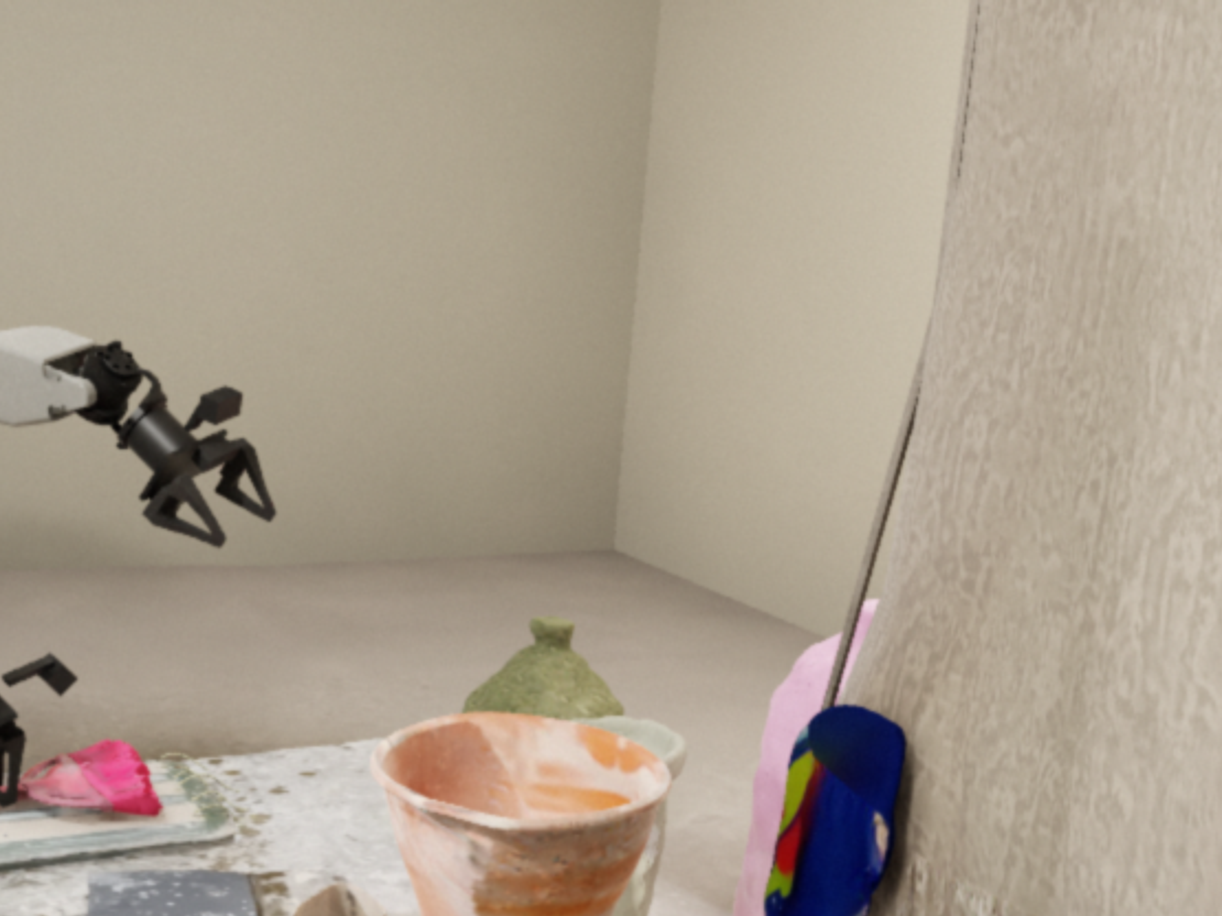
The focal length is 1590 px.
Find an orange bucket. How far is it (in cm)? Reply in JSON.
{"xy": [514, 903], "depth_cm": 123.4}
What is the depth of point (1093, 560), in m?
1.387
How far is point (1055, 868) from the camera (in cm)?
141.8
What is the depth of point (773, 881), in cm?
180.1
